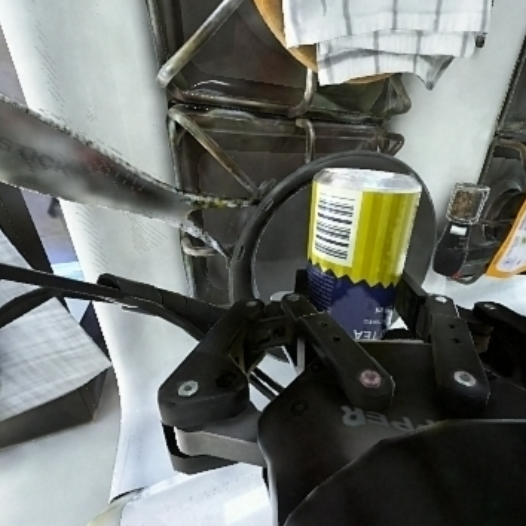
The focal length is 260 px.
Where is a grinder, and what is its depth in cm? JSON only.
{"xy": [467, 195], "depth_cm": 32.4}
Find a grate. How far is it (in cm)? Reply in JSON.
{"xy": [510, 143], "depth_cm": 33.5}
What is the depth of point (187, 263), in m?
0.251
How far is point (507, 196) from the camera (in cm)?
41.9
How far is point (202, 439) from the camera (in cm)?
7.0
